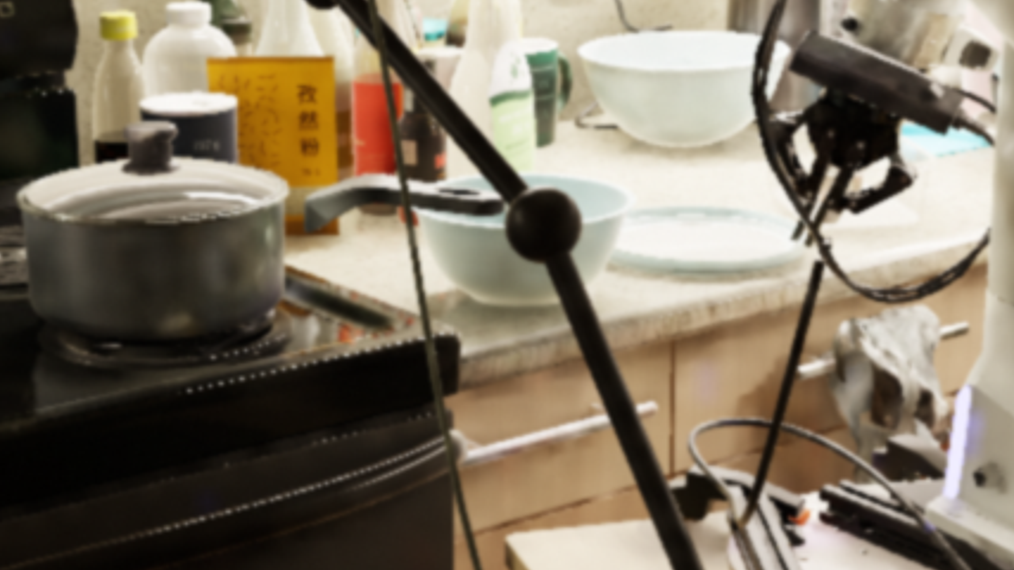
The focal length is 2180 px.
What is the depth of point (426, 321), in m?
1.21
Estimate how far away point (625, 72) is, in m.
2.23
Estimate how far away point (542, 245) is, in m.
1.21
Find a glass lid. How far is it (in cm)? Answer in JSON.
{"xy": [153, 181], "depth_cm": 153.0}
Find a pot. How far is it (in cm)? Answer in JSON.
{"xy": [205, 288], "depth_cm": 150.2}
